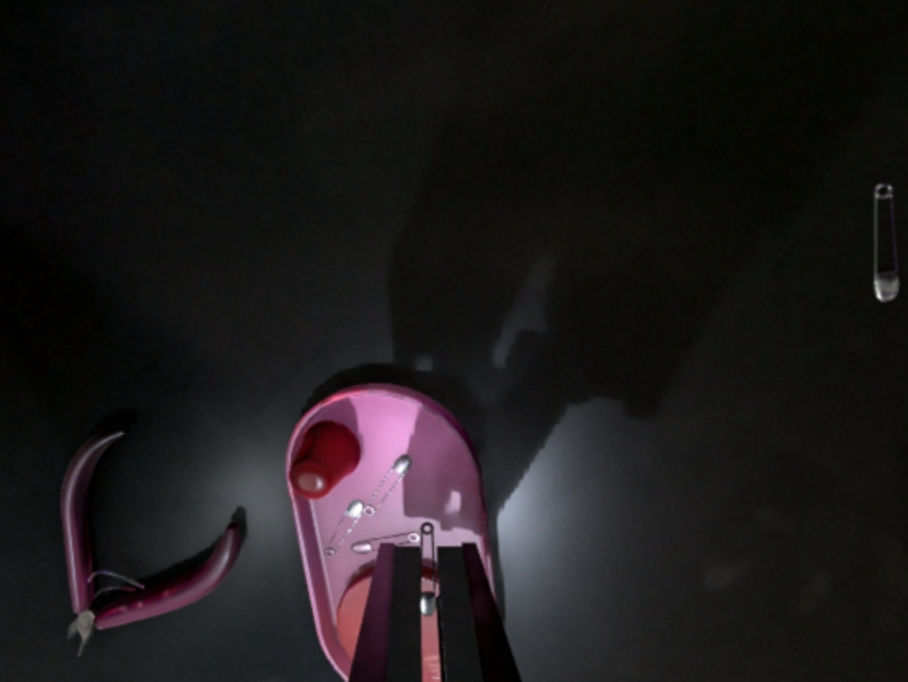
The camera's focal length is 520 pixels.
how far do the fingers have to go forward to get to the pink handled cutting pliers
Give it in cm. 3.8 cm.
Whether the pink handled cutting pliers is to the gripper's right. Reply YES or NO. NO.
